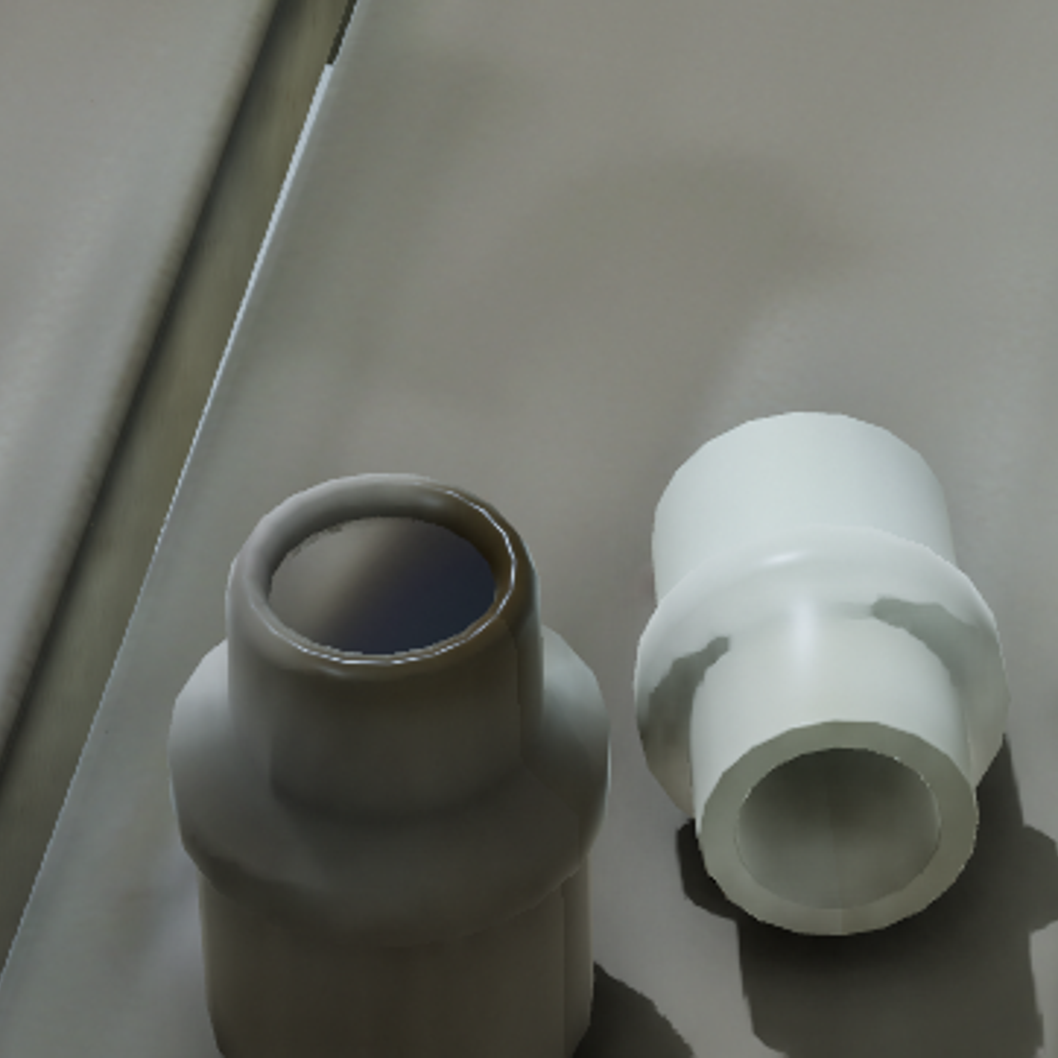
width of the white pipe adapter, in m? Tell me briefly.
I'd put it at 0.030 meters.
